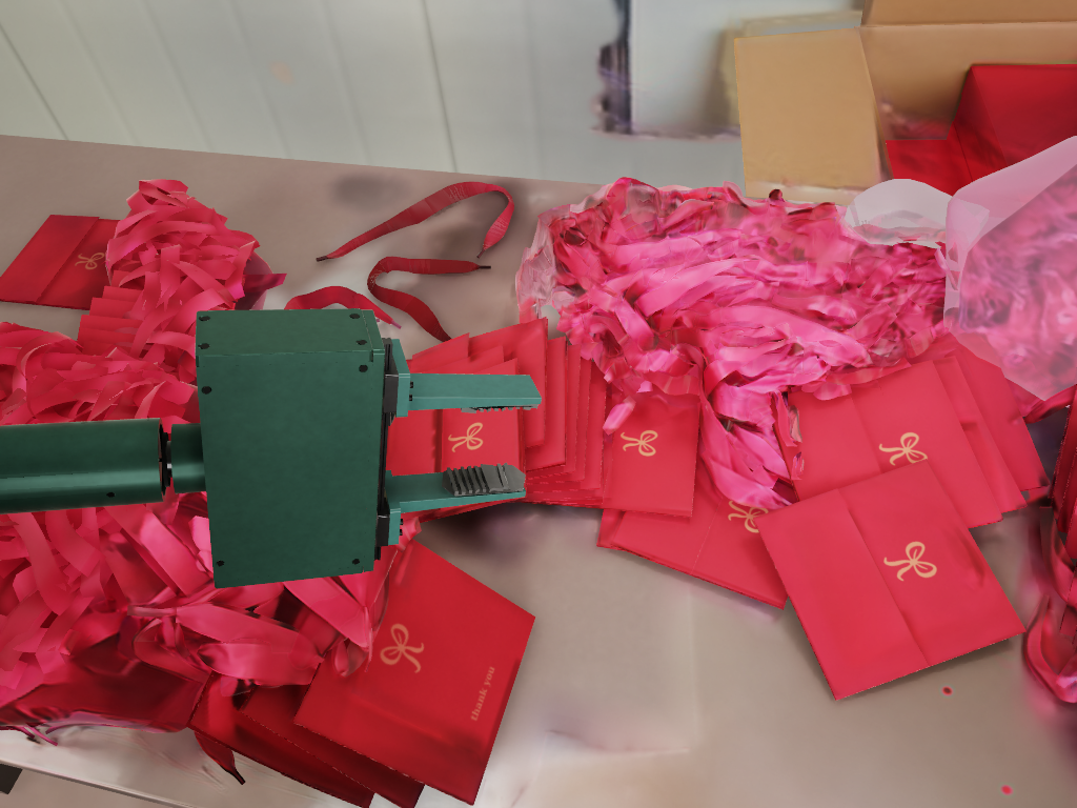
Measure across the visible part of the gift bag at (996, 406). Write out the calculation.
Actual size ≈ 13.1 cm
Edges: (962, 345), (1042, 486)
Size in pixels = sqrt((1042 - 962)^2 + (486 - 345)^2) = 162 px
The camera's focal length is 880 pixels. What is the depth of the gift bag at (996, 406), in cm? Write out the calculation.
Depth = focal length * actual size / size in pixels = 880 * 13.1 / 162 = 71.2 cm
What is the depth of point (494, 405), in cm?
48.0
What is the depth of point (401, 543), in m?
0.607
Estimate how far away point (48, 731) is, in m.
0.649
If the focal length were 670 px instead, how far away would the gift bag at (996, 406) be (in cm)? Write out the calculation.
Depth = focal length * actual size / size in pixels = 670 * 13.1 / 162 = 54.2 cm
